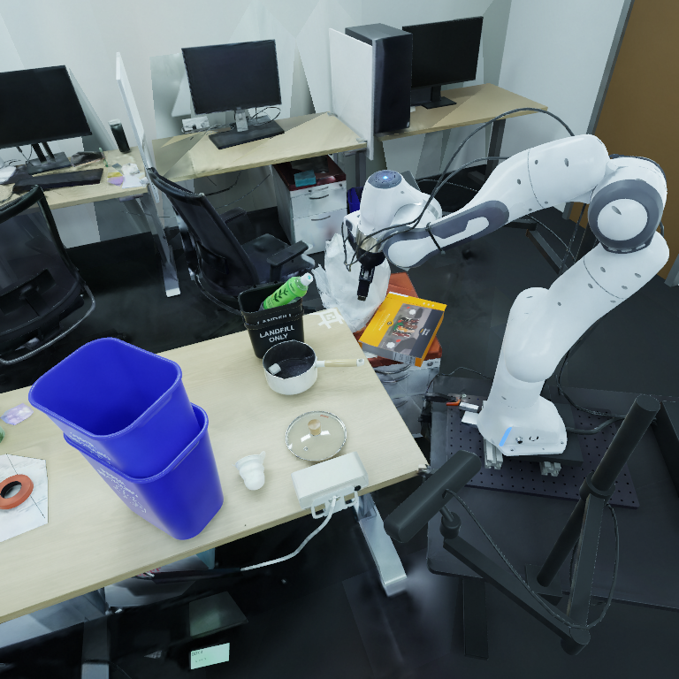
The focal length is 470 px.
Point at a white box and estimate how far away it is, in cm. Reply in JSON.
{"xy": [324, 482], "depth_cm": 114.6}
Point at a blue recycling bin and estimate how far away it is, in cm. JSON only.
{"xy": [132, 395], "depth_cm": 111.0}
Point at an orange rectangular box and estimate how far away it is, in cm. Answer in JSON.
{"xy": [404, 333], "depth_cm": 183.5}
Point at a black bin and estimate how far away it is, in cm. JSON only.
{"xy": [253, 296], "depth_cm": 151.1}
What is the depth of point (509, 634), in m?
1.586
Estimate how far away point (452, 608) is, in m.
1.653
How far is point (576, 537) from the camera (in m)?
0.858
